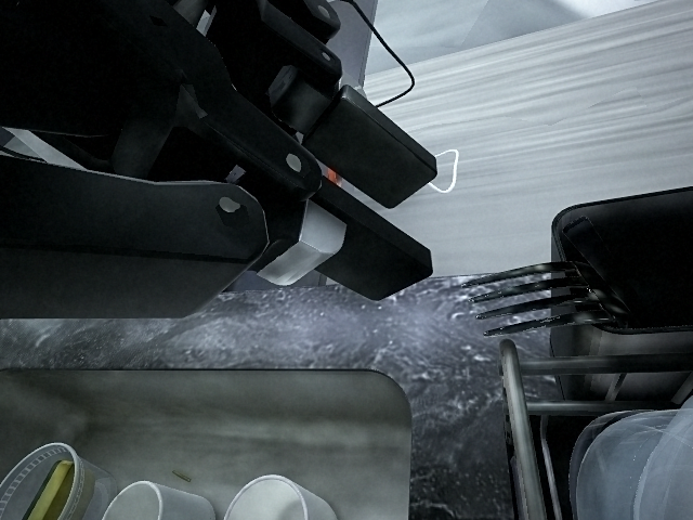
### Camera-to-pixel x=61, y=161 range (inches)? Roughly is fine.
21 inches.

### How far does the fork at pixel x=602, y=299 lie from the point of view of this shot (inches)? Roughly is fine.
5 inches.

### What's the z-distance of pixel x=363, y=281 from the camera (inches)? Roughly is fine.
4 inches.

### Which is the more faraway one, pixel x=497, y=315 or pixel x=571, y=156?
Pixel x=571, y=156.

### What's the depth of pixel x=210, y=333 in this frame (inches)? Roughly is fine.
16 inches.

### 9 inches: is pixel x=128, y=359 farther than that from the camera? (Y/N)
Y.

